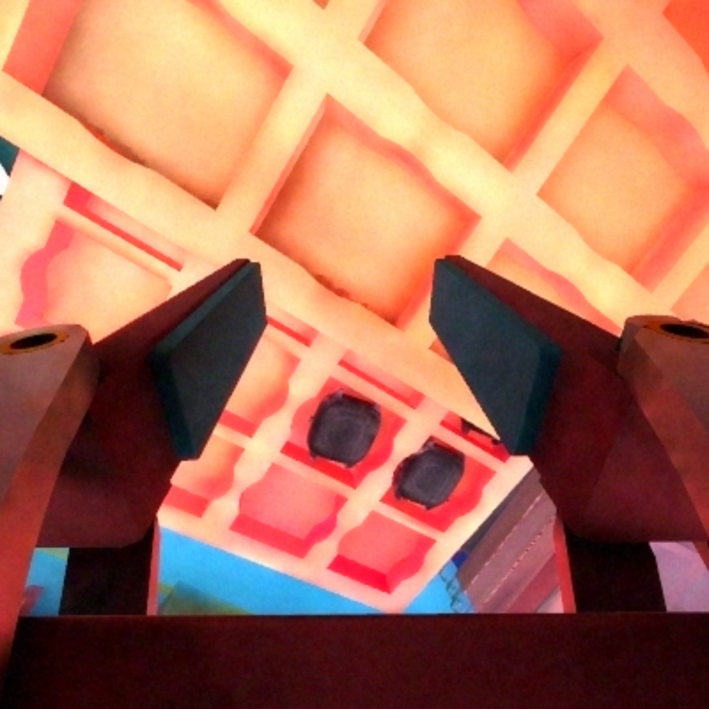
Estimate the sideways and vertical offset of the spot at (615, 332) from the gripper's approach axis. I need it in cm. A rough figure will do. Go 14 centimetres right and 4 centimetres down.
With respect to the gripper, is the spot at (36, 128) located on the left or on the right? Looks like left.
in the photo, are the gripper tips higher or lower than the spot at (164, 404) The gripper tips are higher in the photo.
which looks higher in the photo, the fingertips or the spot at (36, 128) The spot at (36, 128) is higher in the photo.
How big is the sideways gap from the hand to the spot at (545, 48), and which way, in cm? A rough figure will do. From here, 9 centimetres right.
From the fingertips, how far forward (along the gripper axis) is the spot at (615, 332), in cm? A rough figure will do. Close to 6 centimetres.
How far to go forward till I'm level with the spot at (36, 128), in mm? Approximately 44 millimetres.
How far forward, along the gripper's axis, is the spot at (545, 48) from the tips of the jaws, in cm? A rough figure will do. I'd say 9 centimetres.
